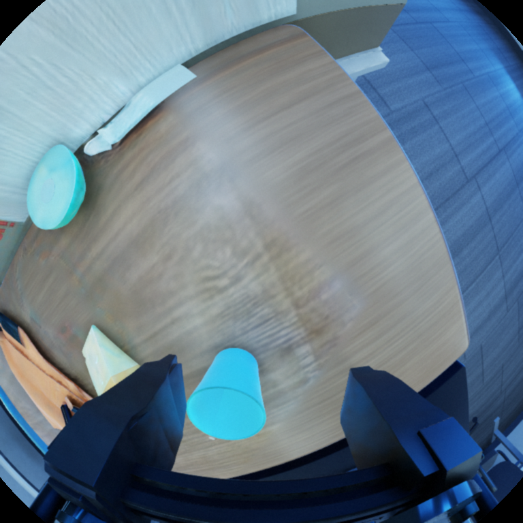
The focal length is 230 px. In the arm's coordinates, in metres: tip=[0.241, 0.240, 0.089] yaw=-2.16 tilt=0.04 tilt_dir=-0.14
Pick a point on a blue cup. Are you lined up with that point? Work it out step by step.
Blue cup: pixel (234, 418)
Going straight down, the gripper lands at: (264, 306)
Error right in the image ≈ -0.018 m
Error up in the image ≈ -0.064 m
Image right, in the arm's axes = (cos(yaw), sin(yaw)) = (cos(-2.16), sin(-2.16)) = (-0.556, -0.831)
Image up, in the arm's axes = (-sin(yaw), cos(yaw)) = (0.831, -0.556)
Move = error right × image right + error up × image up = -0.018 × (-0.556, -0.831) + (-0.064) × (0.831, -0.556) = (-0.043, 0.051) m
New position = tip + move = (0.241, 0.240) + (-0.043, 0.051) = (0.198, 0.291) m
Distance to move = √((-0.043)² + 0.051²) = 0.067 m
Lined up (within 0.02 m)? 0.067 ≥ 0.02, so no
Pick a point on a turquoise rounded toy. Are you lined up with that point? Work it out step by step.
Turquoise rounded toy: pixel (67, 192)
Going straight down, the gripper lands at: (264, 306)
Error right in the image ≈ -0.128 m
Error up in the image ≈ 0.079 m
Image right, in the arm's axes = (cos(yaw), sin(yaw)) = (cos(-2.16), sin(-2.16)) = (-0.556, -0.831)
Image up, in the arm's axes = (-sin(yaw), cos(yaw)) = (0.831, -0.556)
Move = error right × image right + error up × image up = -0.128 × (-0.556, -0.831) + 0.079 × (0.831, -0.556) = (0.137, 0.062) m
New position = tip + move = (0.241, 0.240) + (0.137, 0.062) = (0.378, 0.302) m
Distance to move = √(0.137² + 0.062²) = 0.150 m
Lined up (within 0.02 m)? 0.150 ≥ 0.02, so no
